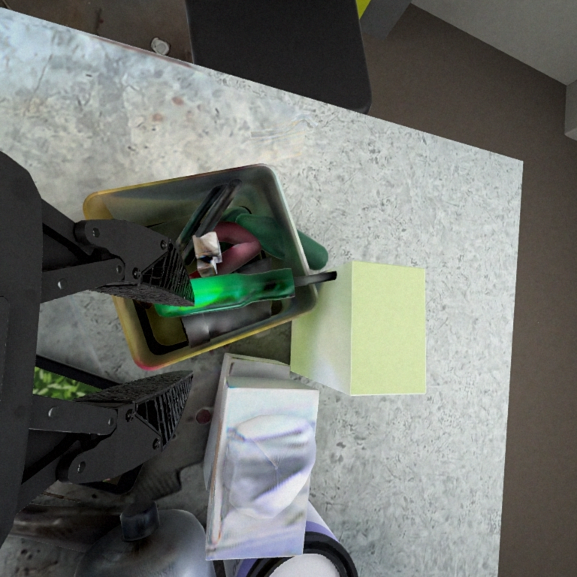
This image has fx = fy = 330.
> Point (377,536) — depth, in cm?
Around 34.5 cm.
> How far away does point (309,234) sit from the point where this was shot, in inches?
Estimated at 14.1 in.
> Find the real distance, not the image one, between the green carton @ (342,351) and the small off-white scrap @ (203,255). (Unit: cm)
About 12.4 cm.
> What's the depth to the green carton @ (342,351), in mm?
230 mm.
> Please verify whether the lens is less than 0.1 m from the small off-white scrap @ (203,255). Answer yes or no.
no
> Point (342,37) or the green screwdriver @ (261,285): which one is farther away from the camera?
It's point (342,37).
